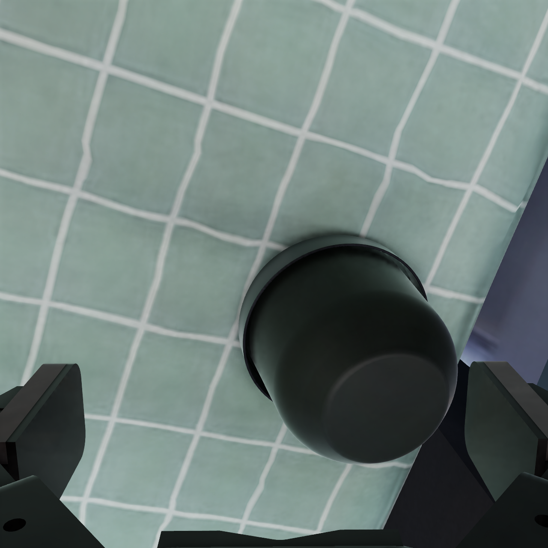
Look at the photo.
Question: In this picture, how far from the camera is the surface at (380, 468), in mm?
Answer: 329mm.

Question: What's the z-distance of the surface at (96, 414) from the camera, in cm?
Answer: 28.4cm.

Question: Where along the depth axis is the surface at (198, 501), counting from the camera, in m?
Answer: 0.317m.

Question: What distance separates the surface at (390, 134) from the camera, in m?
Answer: 0.263m.

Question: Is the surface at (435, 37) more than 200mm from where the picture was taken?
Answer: Yes.

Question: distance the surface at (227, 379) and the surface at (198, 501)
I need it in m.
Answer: 0.068m.

